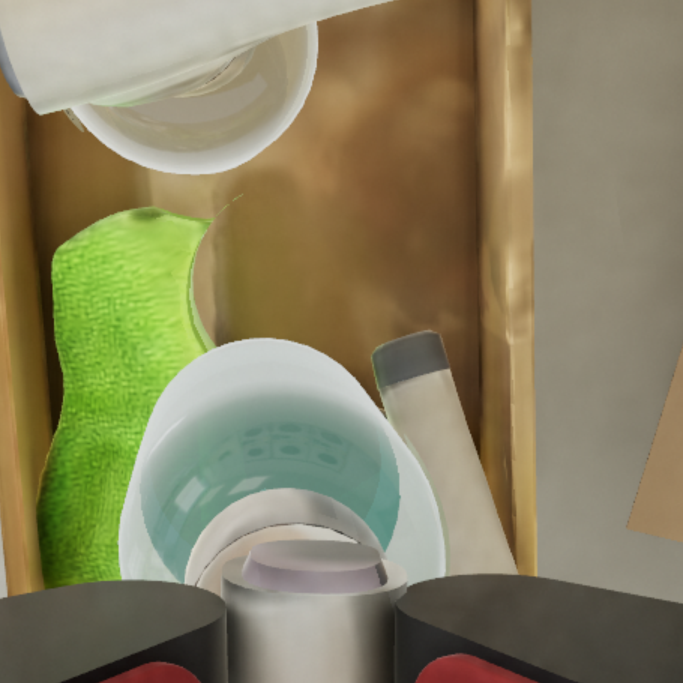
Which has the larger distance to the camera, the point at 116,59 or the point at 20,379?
point at 20,379
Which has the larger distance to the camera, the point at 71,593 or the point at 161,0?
point at 161,0
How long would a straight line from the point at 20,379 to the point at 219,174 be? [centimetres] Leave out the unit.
9.4
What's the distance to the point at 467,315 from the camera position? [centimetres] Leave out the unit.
49.4
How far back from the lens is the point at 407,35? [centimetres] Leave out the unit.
48.2
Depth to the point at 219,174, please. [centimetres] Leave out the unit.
48.5
